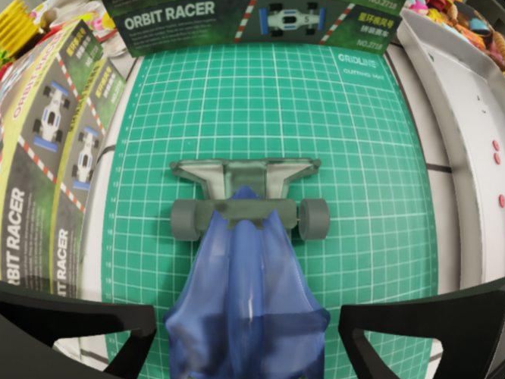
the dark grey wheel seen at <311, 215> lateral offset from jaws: 3 centimeters to the right.
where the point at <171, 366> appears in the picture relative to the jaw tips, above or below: Below.
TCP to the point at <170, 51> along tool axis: 5 centimeters.
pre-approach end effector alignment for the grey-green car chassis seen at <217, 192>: 2 centimeters to the left / 6 centimeters up.
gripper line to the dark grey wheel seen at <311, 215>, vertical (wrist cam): 5 centimeters up.
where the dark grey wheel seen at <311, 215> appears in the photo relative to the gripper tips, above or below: Above.
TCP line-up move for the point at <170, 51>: 7 centimeters to the left / 18 centimeters up.
